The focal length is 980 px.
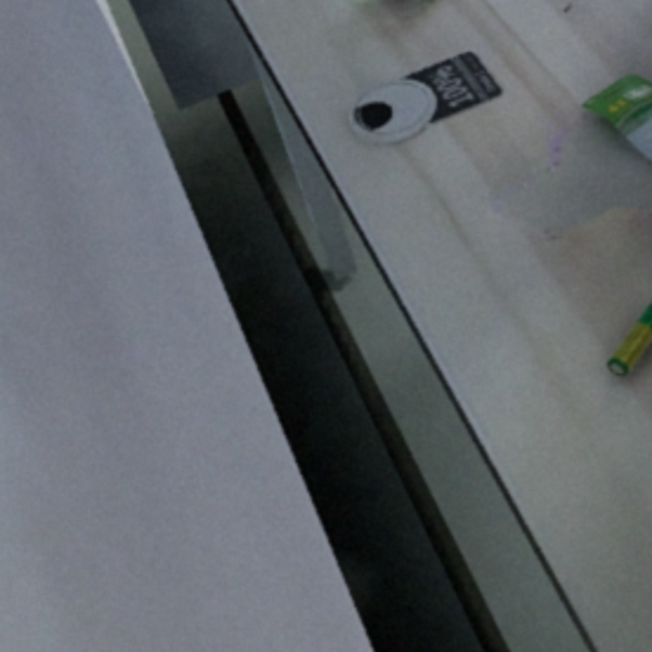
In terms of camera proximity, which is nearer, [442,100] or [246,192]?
[442,100]

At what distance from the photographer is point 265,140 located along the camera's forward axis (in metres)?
1.89

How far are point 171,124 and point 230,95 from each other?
12.8 centimetres

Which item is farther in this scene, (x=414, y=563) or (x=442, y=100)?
(x=414, y=563)

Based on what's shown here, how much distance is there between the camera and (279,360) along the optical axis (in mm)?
1563

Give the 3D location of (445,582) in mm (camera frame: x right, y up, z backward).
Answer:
(156, -338, -1268)

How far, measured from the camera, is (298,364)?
5.079 feet

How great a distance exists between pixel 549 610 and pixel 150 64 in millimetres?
1426

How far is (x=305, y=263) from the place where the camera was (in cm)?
165.1

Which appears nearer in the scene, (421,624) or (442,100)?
(442,100)

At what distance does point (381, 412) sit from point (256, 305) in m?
0.33

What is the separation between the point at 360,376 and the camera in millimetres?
1483

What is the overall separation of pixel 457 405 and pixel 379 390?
0.88 m

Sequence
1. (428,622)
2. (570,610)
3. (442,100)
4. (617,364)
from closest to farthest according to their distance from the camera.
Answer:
(570,610)
(617,364)
(442,100)
(428,622)

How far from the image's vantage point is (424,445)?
55.29 inches

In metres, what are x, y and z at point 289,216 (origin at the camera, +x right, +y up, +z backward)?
(-0.061, 0.187, -1.727)

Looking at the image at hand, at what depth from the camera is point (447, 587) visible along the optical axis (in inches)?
49.74

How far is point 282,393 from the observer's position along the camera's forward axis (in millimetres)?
1522

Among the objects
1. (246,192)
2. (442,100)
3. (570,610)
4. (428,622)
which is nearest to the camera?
(570,610)

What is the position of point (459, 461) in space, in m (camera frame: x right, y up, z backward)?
(0.188, -0.193, -1.373)

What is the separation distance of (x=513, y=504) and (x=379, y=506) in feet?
2.78

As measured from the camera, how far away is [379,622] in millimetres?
1257

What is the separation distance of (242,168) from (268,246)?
0.21m
